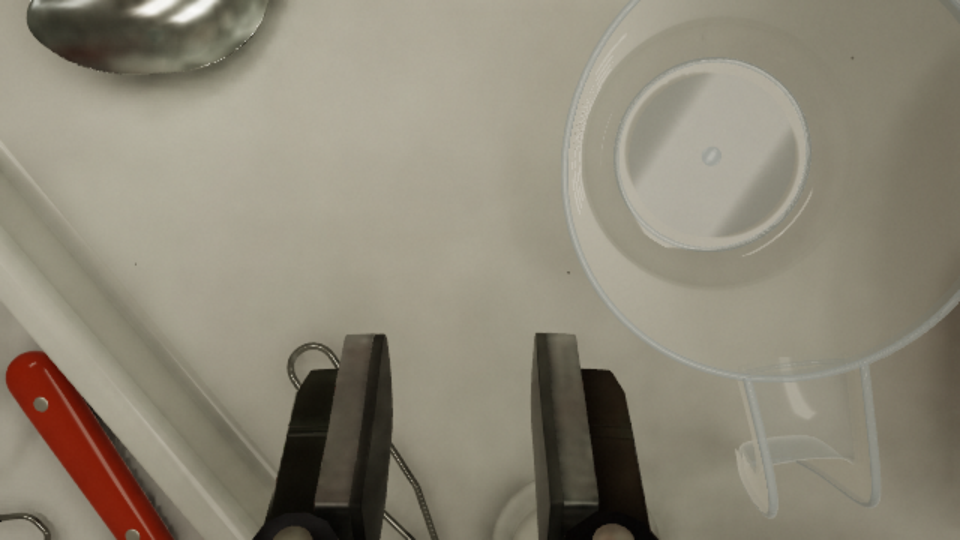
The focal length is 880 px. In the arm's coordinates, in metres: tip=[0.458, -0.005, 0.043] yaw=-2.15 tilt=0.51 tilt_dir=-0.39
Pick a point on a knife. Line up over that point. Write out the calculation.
Knife: pixel (56, 408)
Where the gripper would land: (505, 279)
Offset right in the picture: about -0.139 m
Offset up in the picture: about -0.042 m
Picture right, in the arm's axes = (cos(yaw), sin(yaw)) = (cos(-2.15), sin(-2.15)) = (-0.547, -0.837)
Picture up, in the arm's axes = (-sin(yaw), cos(yaw)) = (0.837, -0.547)
Move = offset right * picture right + offset up * picture up = -0.139 * (-0.547, -0.837) + (-0.042) * (0.837, -0.547) = (0.041, 0.139) m
Target = tip + move = (0.458, -0.005) + (0.041, 0.139) = (0.499, 0.134) m
Length of the move = sqrt(0.041^2 + 0.139^2) = 0.145 m
Already lined up (within 0.02 m)? 0.145 >= 0.02, so no
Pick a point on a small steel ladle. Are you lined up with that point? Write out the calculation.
Small steel ladle: pixel (428, 521)
Where the gripper would land: (505, 279)
Offset right in the picture: about -0.023 m
Offset up in the picture: about -0.074 m
Picture right, in the arm's axes = (cos(yaw), sin(yaw)) = (cos(-2.15), sin(-2.15)) = (-0.547, -0.837)
Picture up, in the arm's axes = (-sin(yaw), cos(yaw)) = (0.837, -0.547)
Move = offset right * picture right + offset up * picture up = -0.023 * (-0.547, -0.837) + (-0.074) * (0.837, -0.547) = (-0.049, 0.060) m
Target = tip + move = (0.458, -0.005) + (-0.049, 0.060) = (0.409, 0.055) m
Length of the move = sqrt((-0.049)^2 + 0.060^2) = 0.077 m
Lined up (within 0.02 m)? 0.077 >= 0.02, so no
